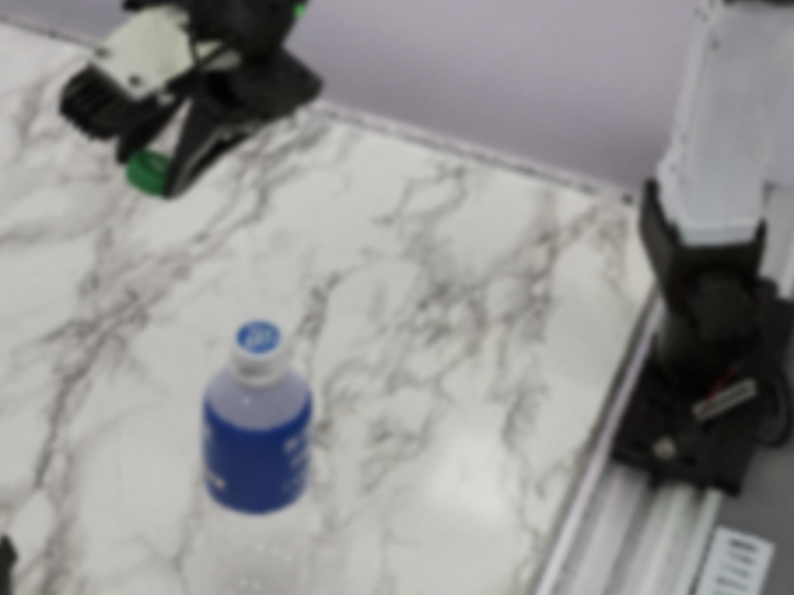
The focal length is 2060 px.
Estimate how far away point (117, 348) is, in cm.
138.1
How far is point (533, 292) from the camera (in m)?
1.46
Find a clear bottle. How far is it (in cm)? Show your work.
Location: (250, 488)
Endpoints: (202, 488), (311, 488)
Apparent span = 311 - 202 = 109 px
Physical span ~ 6.1 cm
Depth = focal length * physical span / apparent span = 2060 * 6.1 / 109 = 115.3 cm
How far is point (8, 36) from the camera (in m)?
1.62
